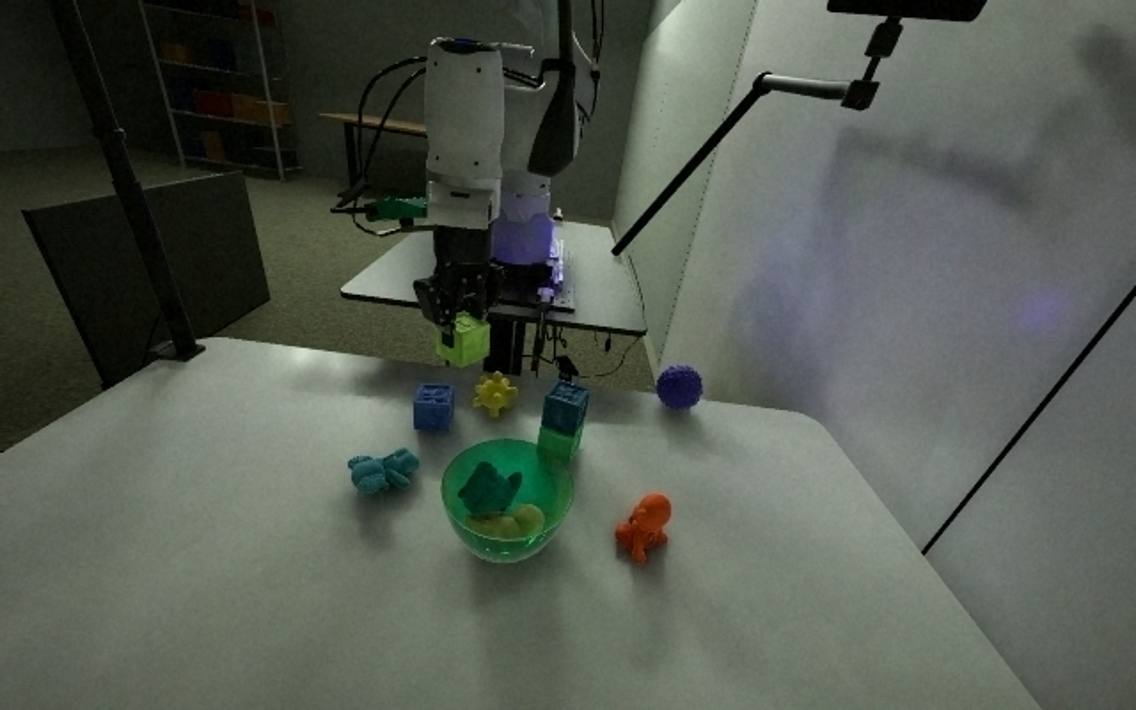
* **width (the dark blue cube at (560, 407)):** 2.5 in
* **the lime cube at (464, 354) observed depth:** 23.3 in
